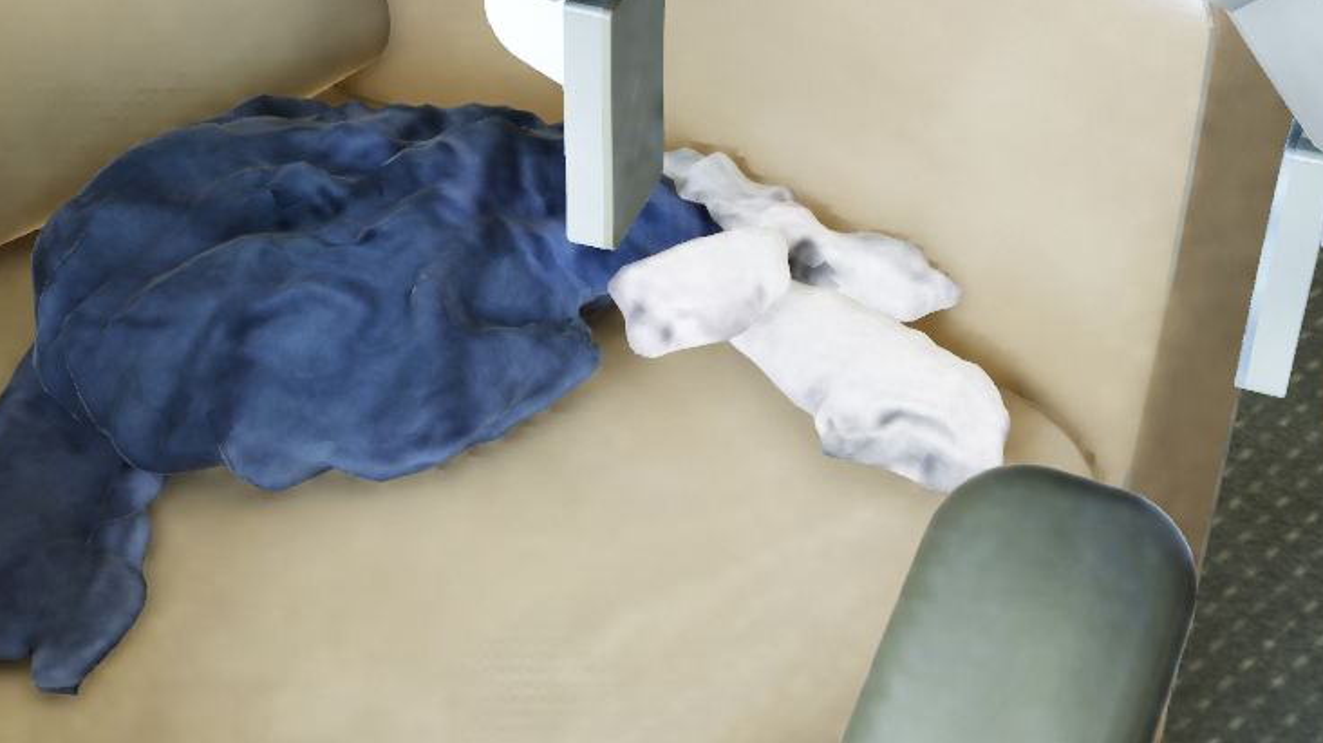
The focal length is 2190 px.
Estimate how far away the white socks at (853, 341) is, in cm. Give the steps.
True span ≈ 16.8 cm
Edge pixels: (662, 251), (1008, 415)
Apparent span = √((1008 − 662)² + (415 − 251)²) = 383 px
Distance = focal length × true span / apparent span = 2190 × 16.8 / 383 = 96.1 cm
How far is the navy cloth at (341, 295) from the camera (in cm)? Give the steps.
True span ≈ 25.1 cm
Edge pixels: (32, 282), (605, 307)
Apparent span = √((605 − 32)² + (307 − 282)²) = 574 px
Distance = focal length × true span / apparent span = 2190 × 25.1 / 574 = 95.8 cm
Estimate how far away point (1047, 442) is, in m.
1.011
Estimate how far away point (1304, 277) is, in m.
0.270
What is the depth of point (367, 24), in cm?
123.1
